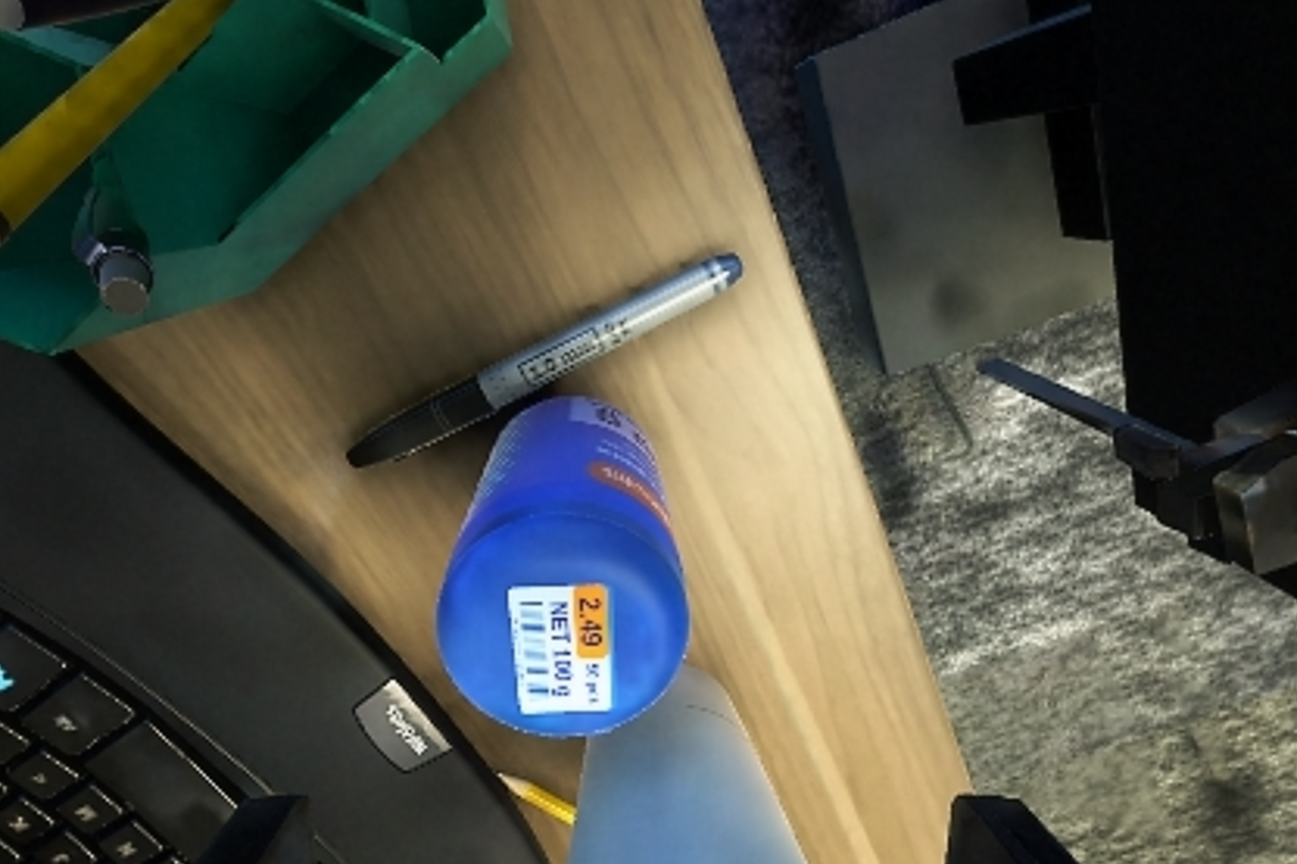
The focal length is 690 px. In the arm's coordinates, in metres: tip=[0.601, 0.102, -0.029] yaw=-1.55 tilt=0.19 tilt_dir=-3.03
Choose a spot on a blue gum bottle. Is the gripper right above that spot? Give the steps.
Blue gum bottle: at (550, 553)
Where the gripper would land: (621, 632)
Offset right in the picture: about -0.014 m
Offset up in the picture: about 0.018 m
Picture right, in the arm's axes = (cos(yaw), sin(yaw)) = (cos(-1.55), sin(-1.55)) = (0.021, -1.000)
Picture up, in the arm's axes = (-sin(yaw), cos(yaw)) = (1.000, 0.021)
Move = offset right * picture right + offset up * picture up = -0.014 * (0.021, -1.000) + 0.018 * (1.000, 0.021) = (0.018, 0.014) m
Goal = tip + move = (0.601, 0.102) + (0.018, 0.014) = (0.619, 0.116) m
Length of the move = sqrt(0.018^2 + 0.014^2) = 0.023 m
Lined up (within 0.02 m)? 0.023 >= 0.02, so no
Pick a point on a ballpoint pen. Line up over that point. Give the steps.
Ballpoint pen: at (110, 269)
Where the gripper would land: (621, 632)
Offset right in the picture: about -0.077 m
Offset up in the picture: about 0.073 m
Picture right, in the arm's axes = (cos(yaw), sin(yaw)) = (cos(-1.55), sin(-1.55)) = (0.021, -1.000)
Picture up, in the arm's axes = (-sin(yaw), cos(yaw)) = (1.000, 0.021)
Move = offset right * picture right + offset up * picture up = -0.077 * (0.021, -1.000) + 0.073 * (1.000, 0.021) = (0.071, 0.079) m
Goal = tip + move = (0.601, 0.102) + (0.071, 0.079) = (0.672, 0.181) m
Length of the move = sqrt(0.071^2 + 0.079^2) = 0.106 m
Lined up before the move (within 0.02 m)? 0.106 >= 0.02, so no
